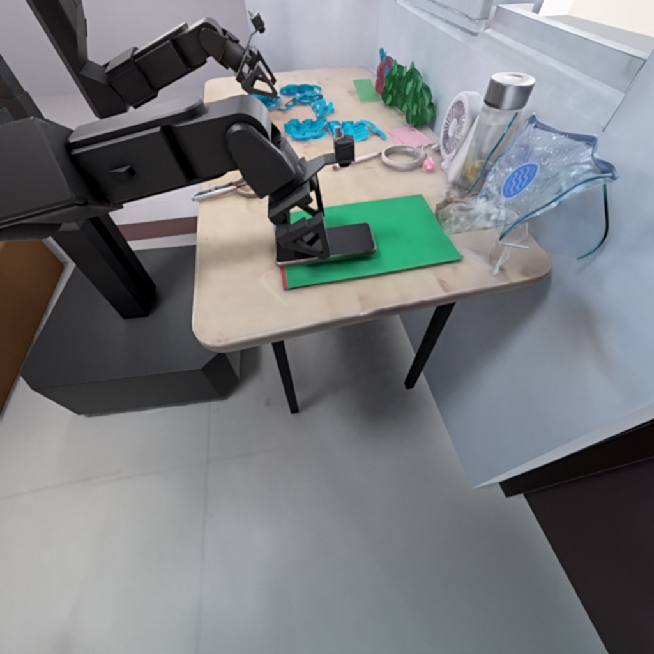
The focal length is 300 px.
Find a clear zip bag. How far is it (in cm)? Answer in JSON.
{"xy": [573, 191], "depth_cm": 36.6}
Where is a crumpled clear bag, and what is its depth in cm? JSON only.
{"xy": [455, 210], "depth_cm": 54.1}
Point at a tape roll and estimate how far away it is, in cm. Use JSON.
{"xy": [396, 148], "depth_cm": 73.0}
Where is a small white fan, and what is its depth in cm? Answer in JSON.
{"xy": [454, 128], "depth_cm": 65.1}
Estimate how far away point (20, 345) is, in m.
1.211
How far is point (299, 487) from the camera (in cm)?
94.3
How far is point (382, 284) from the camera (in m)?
0.476
